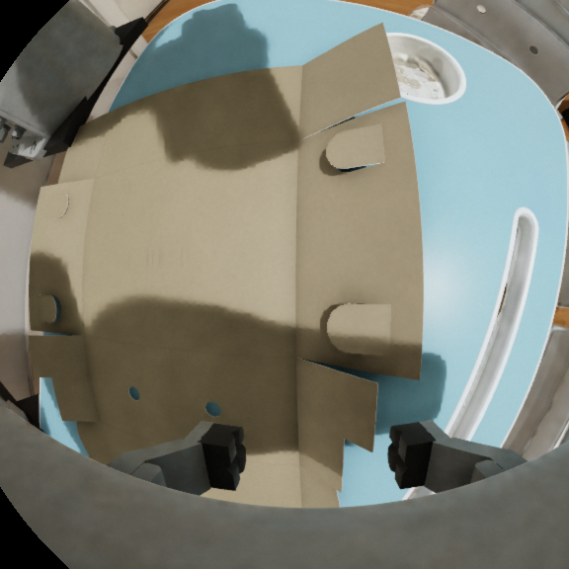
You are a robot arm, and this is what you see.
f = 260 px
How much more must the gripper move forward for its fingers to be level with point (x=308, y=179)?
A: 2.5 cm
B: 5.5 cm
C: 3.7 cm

C

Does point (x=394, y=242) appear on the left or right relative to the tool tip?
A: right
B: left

A

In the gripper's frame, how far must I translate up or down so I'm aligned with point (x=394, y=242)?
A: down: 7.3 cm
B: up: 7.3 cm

B

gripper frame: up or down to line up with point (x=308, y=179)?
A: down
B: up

B

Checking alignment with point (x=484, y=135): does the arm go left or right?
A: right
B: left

A

